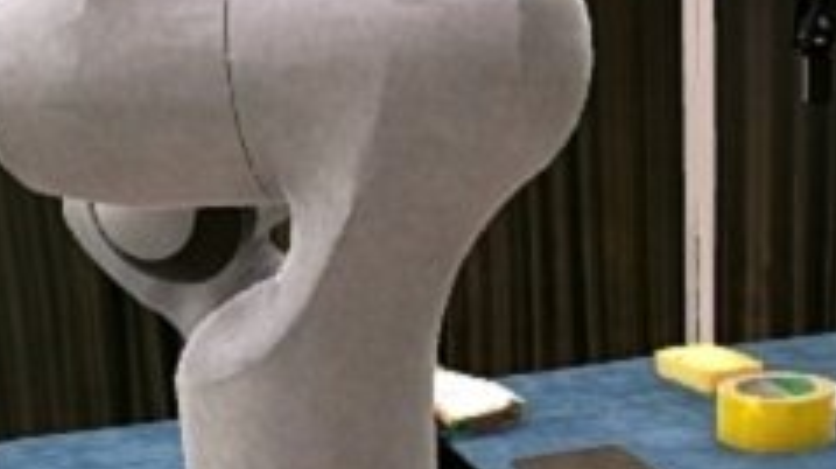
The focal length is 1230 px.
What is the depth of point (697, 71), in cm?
167.7
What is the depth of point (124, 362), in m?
1.440
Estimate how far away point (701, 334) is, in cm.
176.9
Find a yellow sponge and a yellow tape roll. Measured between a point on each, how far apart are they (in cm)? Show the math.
Yellow sponge: pixel (694, 369), depth ≈ 130.1 cm
Yellow tape roll: pixel (788, 404), depth ≈ 108.4 cm
Offset across the image ≈ 5.5 cm
Depth offset = 130.1 - 108.4 = 21.7 cm
Total distance = √(offset across the image² + depth offset²) = √(5.5² + 21.7²) = 22.4 cm
